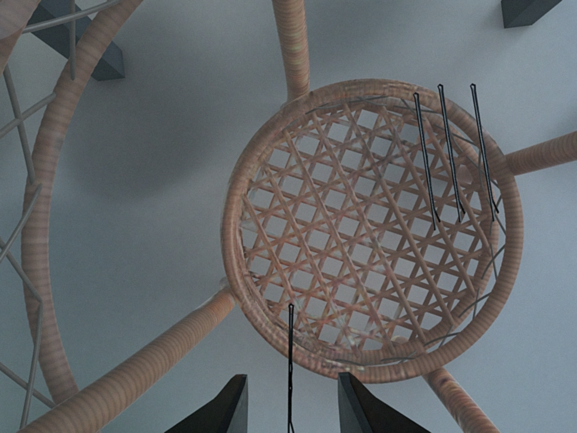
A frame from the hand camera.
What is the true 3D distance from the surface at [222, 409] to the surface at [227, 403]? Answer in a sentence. Going straight from the surface at [222, 409] to the surface at [227, 403] covers 0.2 inches.
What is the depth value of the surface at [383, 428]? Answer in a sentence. Along the camera's viewing axis, the surface at [383, 428] is 5.4 inches out.
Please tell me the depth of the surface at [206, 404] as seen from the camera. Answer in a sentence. The picture puts the surface at [206, 404] at a depth of 6.1 inches.
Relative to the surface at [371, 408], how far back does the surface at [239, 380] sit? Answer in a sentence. The surface at [239, 380] sits deeper in the scene than the surface at [371, 408], by 1.1 inches.
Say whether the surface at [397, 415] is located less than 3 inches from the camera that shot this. No
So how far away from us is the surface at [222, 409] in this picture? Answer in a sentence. The range from the camera to the surface at [222, 409] is 6.0 inches.
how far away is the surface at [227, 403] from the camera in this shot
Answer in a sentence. From the lens, the surface at [227, 403] is about 6.2 inches away.
